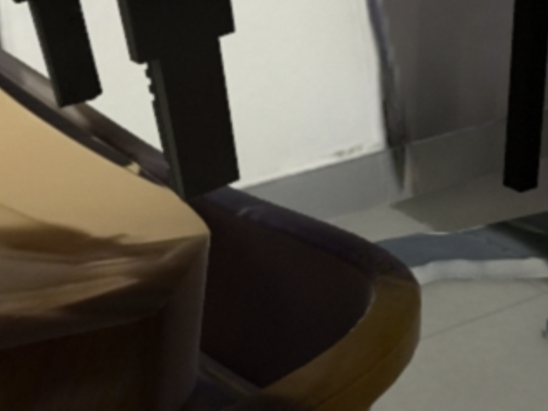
Q: What's the z-distance of the spot at pixel (456, 221) from the camera in cm? A rough figure will do. Use a full sentence.
A: The estimated depth of the spot at pixel (456, 221) from the camera is 117cm.
Q: How far does the camera sit from the spot at pixel (203, 65) in cm? A rough figure will do. Use a full sentence.
A: The picture puts the spot at pixel (203, 65) at a depth of 19cm.
Q: Let me check the distance from the spot at pixel (75, 56) to the spot at pixel (456, 221). Give it in cm. A rough figure will do. Use a full sentence.
A: The estimated distance from the spot at pixel (456, 221) to the spot at pixel (75, 56) is 96cm.
Q: How far is the spot at pixel (307, 267) from where the picture was taken in cm? A rough figure will do. Tell me briefly.
A: The spot at pixel (307, 267) sits 55cm from the camera.
Q: Quick one: depth of the spot at pixel (137, 193) in cm? A rough figure will do. Use a full sentence.
A: From where the picture was taken, the spot at pixel (137, 193) is about 63cm away.
Q: Give the 3D distance separating the spot at pixel (137, 193) and the spot at pixel (203, 65). Give it in cm. A rough figure will do. Use a full sentence.
A: The distance of the spot at pixel (137, 193) from the spot at pixel (203, 65) is about 45cm.
